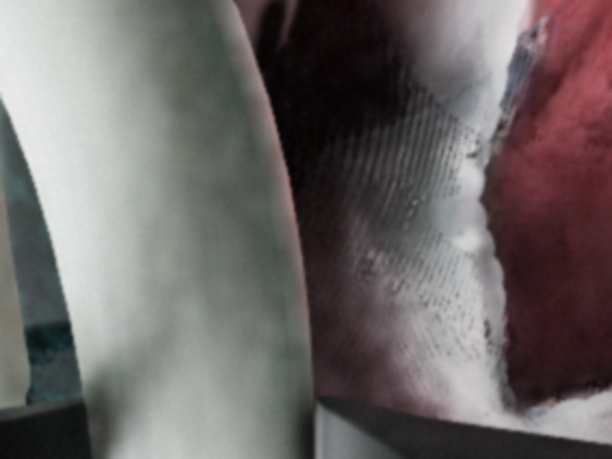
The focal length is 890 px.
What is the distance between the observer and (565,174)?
0.807ft

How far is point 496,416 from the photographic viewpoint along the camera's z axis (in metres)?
0.265

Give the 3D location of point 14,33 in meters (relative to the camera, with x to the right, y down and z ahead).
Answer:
(-0.027, -0.018, 0.083)

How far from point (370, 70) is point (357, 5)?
0.077ft

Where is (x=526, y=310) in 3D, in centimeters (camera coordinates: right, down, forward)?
(6.2, 2.3, 25.3)

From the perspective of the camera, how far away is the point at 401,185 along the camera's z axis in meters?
0.260

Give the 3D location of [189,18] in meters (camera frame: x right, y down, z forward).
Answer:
(-0.011, -0.020, 0.083)

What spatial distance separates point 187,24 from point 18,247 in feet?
0.386

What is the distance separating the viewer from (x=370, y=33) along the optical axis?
0.217 m

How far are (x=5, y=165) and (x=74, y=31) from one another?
0.362 ft

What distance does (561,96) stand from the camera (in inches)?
9.63

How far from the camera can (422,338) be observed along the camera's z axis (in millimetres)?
263

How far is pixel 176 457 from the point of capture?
88 mm

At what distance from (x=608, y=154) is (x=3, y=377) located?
0.568 ft

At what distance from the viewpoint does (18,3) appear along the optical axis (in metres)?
0.081

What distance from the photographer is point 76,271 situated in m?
0.086
